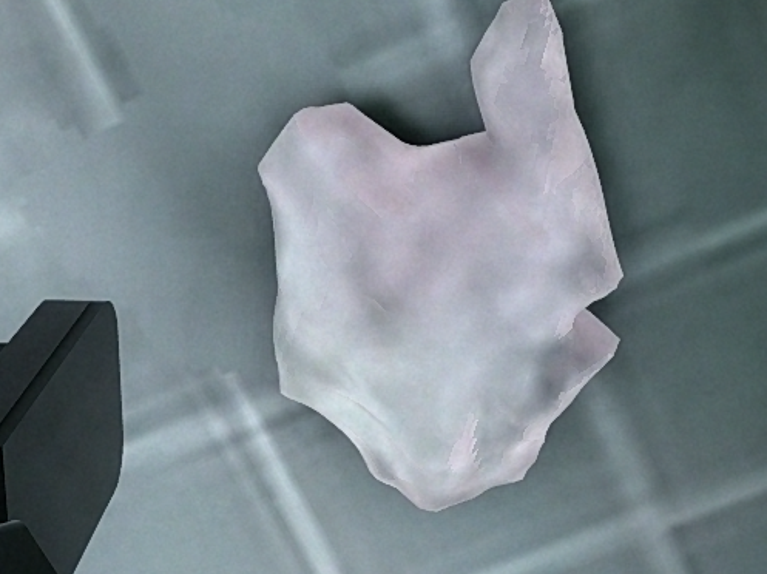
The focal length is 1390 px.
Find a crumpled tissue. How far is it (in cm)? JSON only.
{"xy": [440, 243], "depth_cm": 17.2}
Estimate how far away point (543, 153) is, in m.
0.167
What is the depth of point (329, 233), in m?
0.172
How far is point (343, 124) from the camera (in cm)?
17.4
